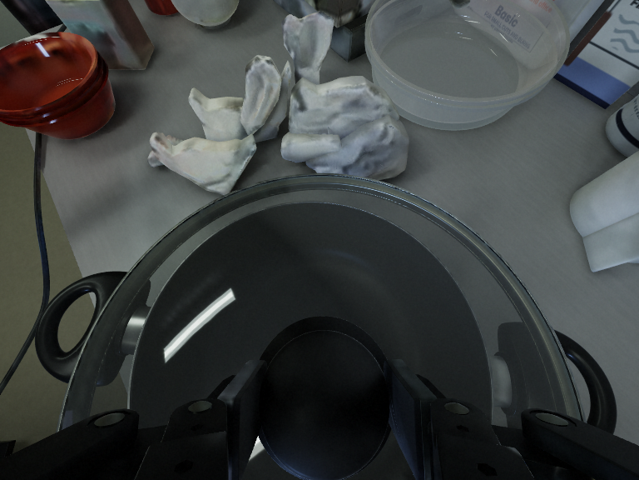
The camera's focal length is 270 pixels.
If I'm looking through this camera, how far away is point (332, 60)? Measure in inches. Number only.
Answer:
18.1
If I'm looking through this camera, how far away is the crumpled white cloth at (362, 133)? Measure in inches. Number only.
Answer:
13.0
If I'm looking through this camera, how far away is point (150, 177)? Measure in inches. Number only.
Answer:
14.8
